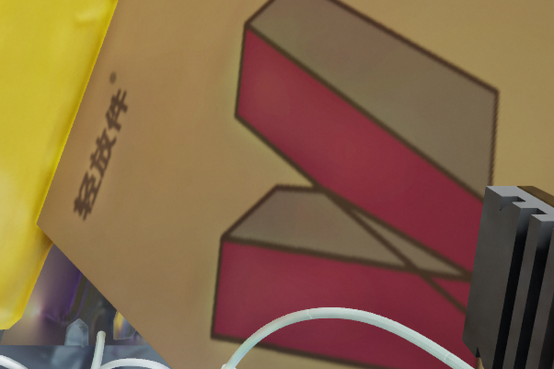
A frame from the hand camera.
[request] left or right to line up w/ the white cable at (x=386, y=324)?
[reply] right
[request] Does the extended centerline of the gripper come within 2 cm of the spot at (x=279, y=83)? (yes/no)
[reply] no
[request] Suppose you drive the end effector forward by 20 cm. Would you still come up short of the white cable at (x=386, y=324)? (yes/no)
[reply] no
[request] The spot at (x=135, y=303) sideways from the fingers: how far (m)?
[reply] 0.036 m to the left
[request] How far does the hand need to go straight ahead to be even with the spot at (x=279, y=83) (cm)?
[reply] about 17.9 cm
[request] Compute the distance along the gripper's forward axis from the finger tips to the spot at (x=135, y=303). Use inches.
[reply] about 7.5 in
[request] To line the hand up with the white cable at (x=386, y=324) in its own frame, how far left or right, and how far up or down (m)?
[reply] 0.060 m to the right, 0.063 m down
